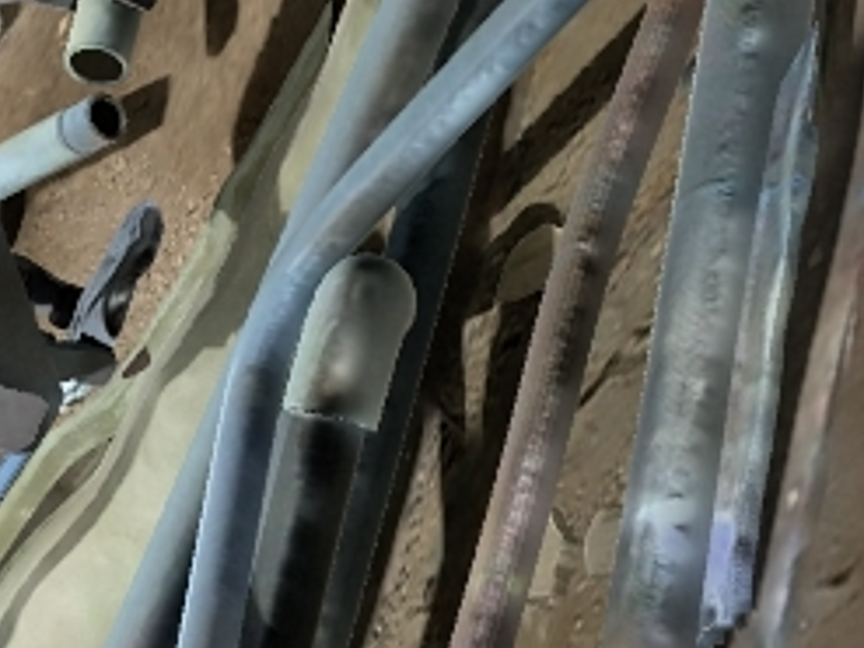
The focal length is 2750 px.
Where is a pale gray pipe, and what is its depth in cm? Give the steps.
Pixel: (739, 117)
Edges: (665, 261), (793, 282)
Apparent size = √((793 - 665)² + (282 - 261)²) = 130 px
Real size ≈ 4.4 cm
Distance from the camera = focal length · real size / apparent size = 2750 · 4.4 / 130 = 93.1 cm
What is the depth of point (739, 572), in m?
0.884
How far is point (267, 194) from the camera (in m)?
1.298
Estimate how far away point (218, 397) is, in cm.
116.1
